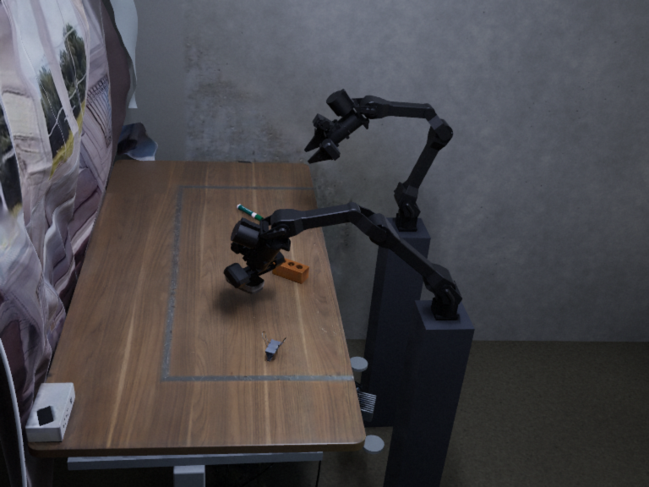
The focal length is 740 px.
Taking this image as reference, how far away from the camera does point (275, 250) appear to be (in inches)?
74.85

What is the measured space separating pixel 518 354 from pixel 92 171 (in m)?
2.080

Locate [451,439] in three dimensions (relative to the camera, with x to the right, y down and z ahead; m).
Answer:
(0.497, 0.765, 2.876)

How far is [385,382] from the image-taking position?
2784 millimetres

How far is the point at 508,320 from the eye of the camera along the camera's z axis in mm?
3396

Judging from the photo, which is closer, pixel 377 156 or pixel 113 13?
pixel 113 13

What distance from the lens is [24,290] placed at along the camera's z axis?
1490 millimetres

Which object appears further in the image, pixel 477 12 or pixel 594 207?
pixel 594 207

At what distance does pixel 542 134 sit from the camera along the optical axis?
9.640 ft

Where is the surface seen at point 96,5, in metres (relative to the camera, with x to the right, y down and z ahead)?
(-0.696, -0.727, 2.248)

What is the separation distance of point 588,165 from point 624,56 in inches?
17.88

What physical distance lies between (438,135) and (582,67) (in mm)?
863

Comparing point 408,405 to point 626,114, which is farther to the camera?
point 626,114

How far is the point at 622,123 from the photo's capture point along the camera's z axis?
2.944 m

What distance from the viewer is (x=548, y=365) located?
3.317 meters

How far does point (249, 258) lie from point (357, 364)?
35.90 inches

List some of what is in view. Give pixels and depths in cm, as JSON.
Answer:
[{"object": "orange brown block", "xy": [289, 273], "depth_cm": 217.3}, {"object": "white box", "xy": [48, 399], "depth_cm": 162.0}]

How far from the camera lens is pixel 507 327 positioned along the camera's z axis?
3.415 metres
